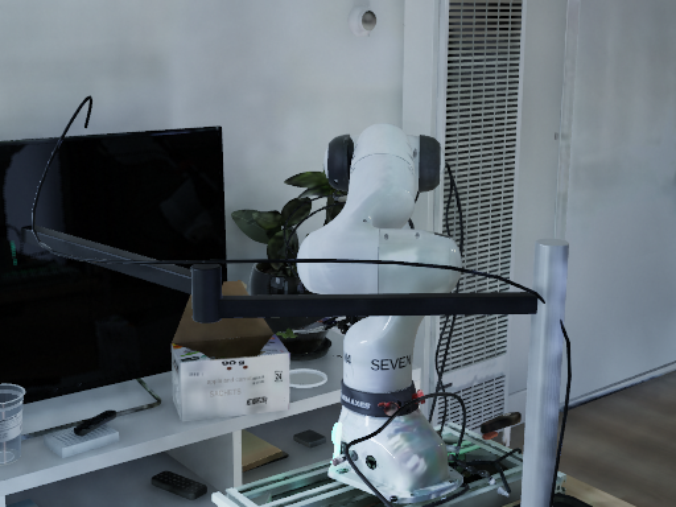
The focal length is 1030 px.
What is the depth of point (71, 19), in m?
2.393
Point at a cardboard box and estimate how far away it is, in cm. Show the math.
Pixel: (201, 398)
Edge pixels: (171, 357), (289, 357)
Apparent size = 289 − 171 = 118 px
Actual size ≈ 26.3 cm
Distance from the camera = focal length × actual size / apparent size = 1030 × 26.3 / 118 = 229.6 cm
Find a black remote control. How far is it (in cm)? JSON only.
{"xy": [78, 429], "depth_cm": 212.8}
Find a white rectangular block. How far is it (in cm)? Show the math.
Pixel: (64, 445)
Edge pixels: (49, 448), (114, 429)
Apparent size = √((114 − 49)² + (448 − 429)²) = 68 px
Actual size ≈ 13.8 cm
Distance from the camera = focal length × actual size / apparent size = 1030 × 13.8 / 68 = 209.0 cm
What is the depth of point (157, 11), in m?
2.529
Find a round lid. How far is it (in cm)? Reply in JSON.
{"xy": [312, 378], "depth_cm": 253.2}
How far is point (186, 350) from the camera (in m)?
2.302
